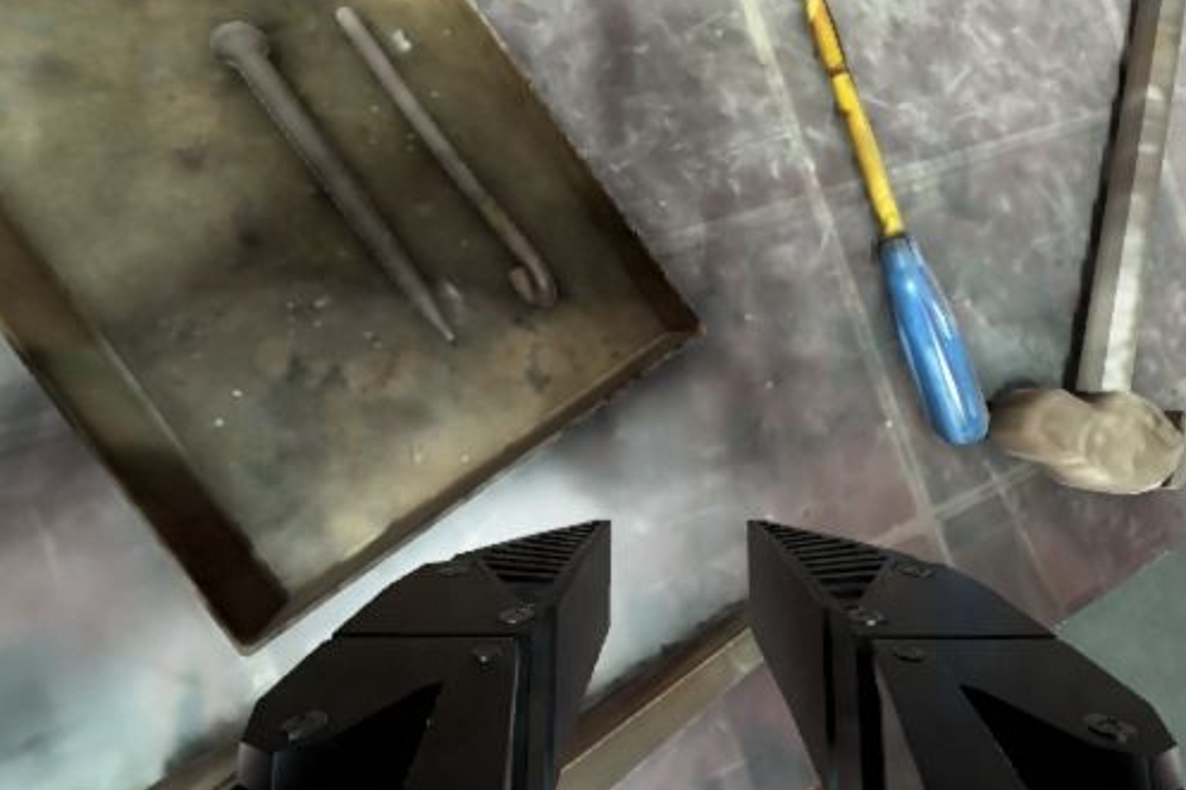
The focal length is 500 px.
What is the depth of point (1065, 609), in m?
0.242
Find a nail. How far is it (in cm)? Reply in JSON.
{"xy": [237, 41], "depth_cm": 16.0}
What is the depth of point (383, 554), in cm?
15.3
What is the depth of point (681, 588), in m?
0.199
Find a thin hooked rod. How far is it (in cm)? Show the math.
Pixel: (414, 113)
Opposite edges: (350, 7), (548, 305)
Apparent span = √((548 − 350)² + (305 − 7)²) = 358 px
Actual span ≈ 12.5 cm
Distance from the camera = focal length × actual span ÷ apparent span = 500 × 12.5 ÷ 358 = 17.5 cm
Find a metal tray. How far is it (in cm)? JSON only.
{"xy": [184, 380], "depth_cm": 16.1}
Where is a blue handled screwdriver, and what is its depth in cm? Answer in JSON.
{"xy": [929, 313], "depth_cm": 21.1}
